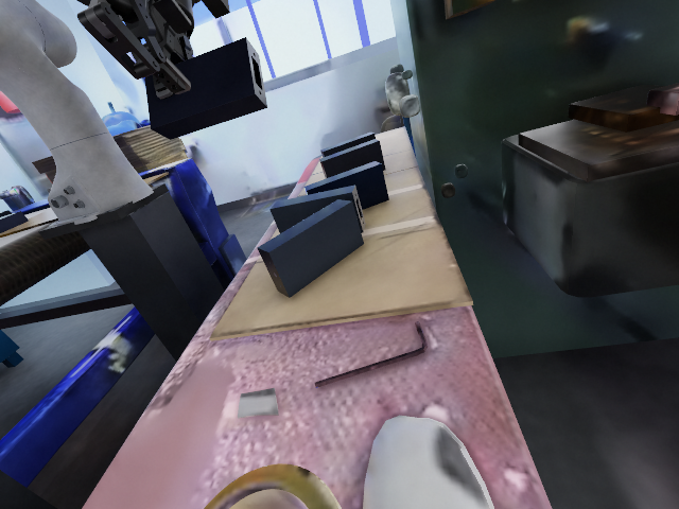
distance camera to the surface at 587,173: 43 cm
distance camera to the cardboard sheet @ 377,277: 43 cm
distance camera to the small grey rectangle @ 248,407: 31 cm
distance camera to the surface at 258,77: 42 cm
